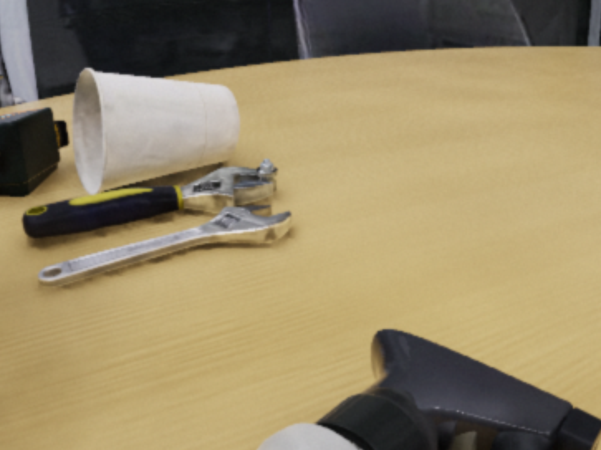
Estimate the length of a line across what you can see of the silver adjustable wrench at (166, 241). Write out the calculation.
Real size ≈ 14.2 cm
Edge pixels: (46, 266), (291, 215)
Size in pixels = √((291 − 46)² + (266 − 215)²) = 250 px
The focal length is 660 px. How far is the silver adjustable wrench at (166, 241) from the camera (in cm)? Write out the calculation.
Distance from the camera = focal length × real size ÷ size in pixels = 660 × 14.2 ÷ 250 = 37.5 cm
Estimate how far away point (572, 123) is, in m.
0.615
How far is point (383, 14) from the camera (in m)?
1.033
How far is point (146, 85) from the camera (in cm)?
42.7
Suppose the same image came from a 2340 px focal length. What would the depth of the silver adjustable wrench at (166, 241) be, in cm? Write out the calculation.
Distance from the camera = focal length × real size ÷ size in pixels = 2340 × 14.2 ÷ 250 = 132.9 cm
